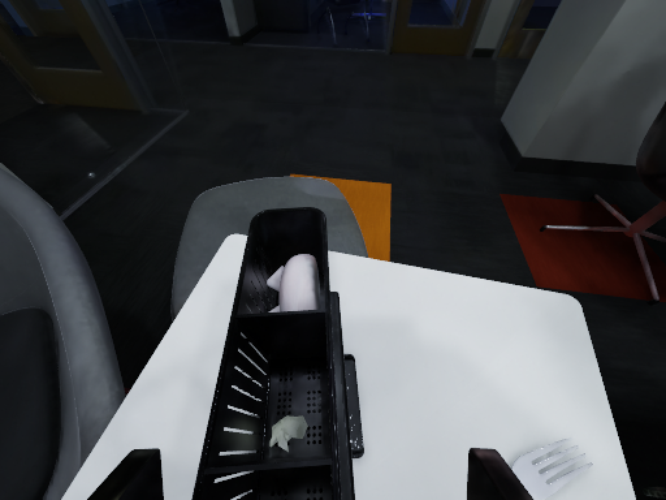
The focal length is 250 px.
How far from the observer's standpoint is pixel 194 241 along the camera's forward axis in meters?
0.672

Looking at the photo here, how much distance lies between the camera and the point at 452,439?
0.207 metres

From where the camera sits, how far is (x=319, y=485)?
0.176 metres

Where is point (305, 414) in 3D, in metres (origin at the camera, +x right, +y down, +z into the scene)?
(-0.022, 0.132, 0.202)

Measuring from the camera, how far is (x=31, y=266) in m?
0.548

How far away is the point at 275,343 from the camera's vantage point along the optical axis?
19.4 centimetres

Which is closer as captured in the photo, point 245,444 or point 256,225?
point 245,444

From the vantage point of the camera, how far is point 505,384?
0.763 ft

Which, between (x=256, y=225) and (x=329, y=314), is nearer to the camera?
(x=329, y=314)

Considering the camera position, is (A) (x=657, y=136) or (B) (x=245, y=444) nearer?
(B) (x=245, y=444)

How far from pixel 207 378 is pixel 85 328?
32.1 centimetres

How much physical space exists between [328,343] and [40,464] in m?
0.530

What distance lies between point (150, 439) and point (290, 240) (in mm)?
200

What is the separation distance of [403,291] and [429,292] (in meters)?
0.030

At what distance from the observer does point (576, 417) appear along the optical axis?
0.713ft

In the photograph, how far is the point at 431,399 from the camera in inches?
8.85

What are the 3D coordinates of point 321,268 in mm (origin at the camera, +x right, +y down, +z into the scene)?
(-12, 21, 275)

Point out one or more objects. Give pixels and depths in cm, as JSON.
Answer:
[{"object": "black cutlery box", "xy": [325, 472], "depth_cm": 18.1}, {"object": "fork", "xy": [537, 486], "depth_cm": 18.7}, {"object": "grey lounge chair", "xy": [653, 146], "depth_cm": 80.0}]
